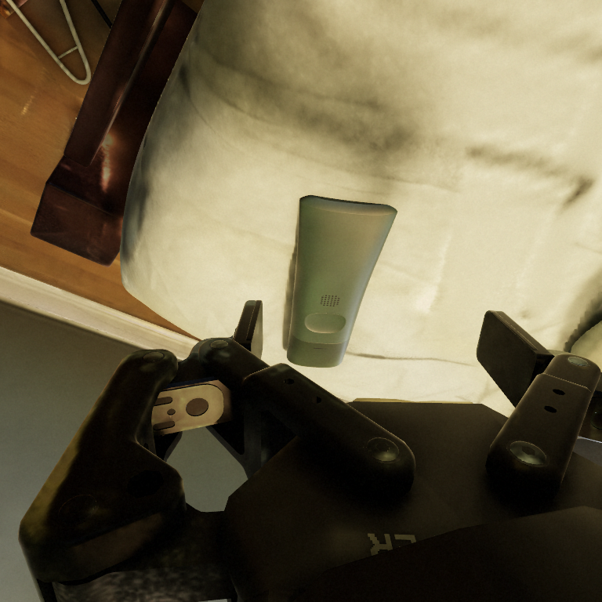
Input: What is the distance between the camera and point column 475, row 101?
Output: Close to 16.1 cm.
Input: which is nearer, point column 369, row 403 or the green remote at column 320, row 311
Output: I'd say point column 369, row 403.
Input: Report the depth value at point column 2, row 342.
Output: It's 124.3 cm away.
